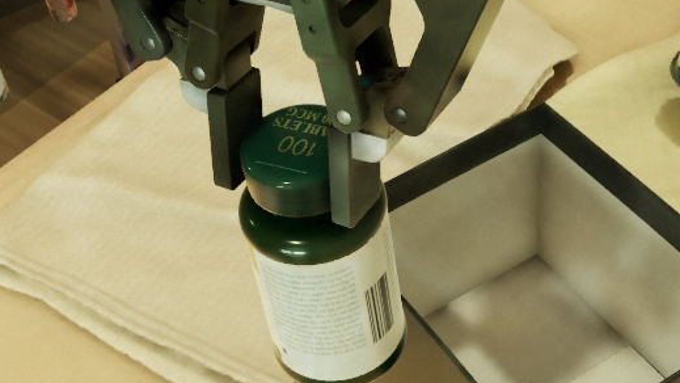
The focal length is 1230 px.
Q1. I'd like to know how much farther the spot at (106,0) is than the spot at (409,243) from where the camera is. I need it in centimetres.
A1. 65.5

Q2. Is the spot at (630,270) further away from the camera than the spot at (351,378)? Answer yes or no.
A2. Yes.

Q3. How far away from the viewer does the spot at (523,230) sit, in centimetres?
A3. 62.0

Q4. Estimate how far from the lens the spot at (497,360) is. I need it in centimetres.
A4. 59.5

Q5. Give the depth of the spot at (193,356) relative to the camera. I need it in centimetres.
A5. 60.9

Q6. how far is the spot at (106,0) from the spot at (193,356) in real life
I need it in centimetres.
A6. 69.9

